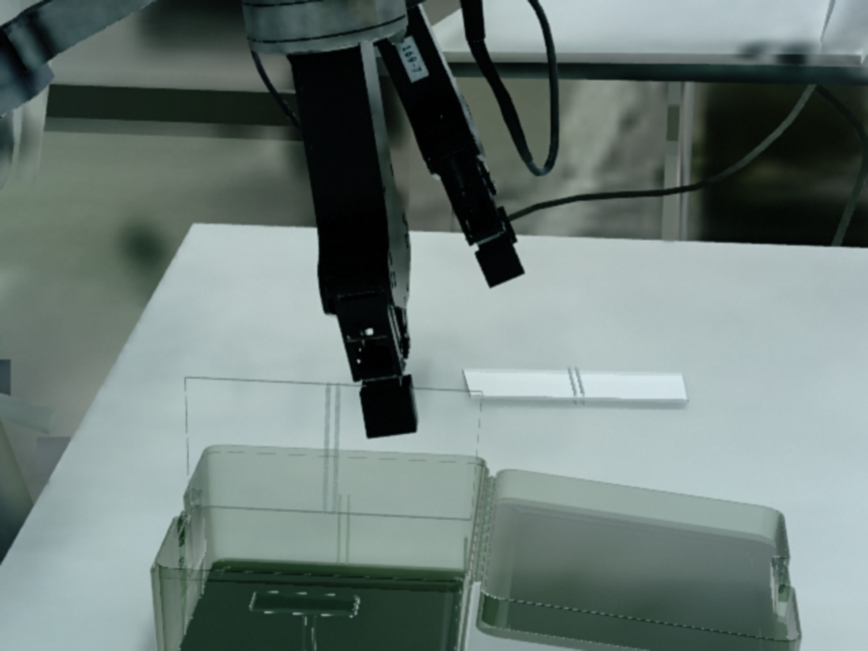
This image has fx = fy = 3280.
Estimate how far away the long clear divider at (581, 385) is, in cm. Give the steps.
True size ≈ 10.5 cm
Edges: (466, 385), (684, 385)
Size in pixels = 684 − 466 = 218 px
Depth = focal length × true size / size in pixels = 3280 × 10.5 / 218 = 158.0 cm
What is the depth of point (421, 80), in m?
1.515
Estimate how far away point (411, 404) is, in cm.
117.5
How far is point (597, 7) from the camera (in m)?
2.089
